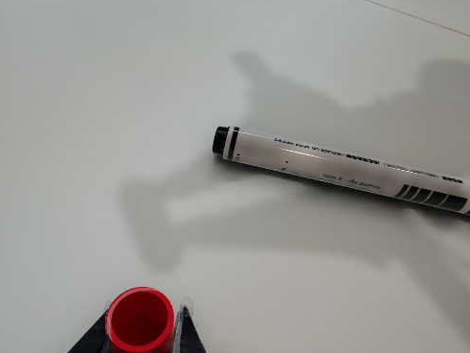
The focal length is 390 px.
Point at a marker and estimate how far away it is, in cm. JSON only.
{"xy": [405, 187], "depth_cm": 16.5}
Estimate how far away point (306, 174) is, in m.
0.171
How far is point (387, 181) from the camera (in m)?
0.166
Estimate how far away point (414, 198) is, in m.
0.167
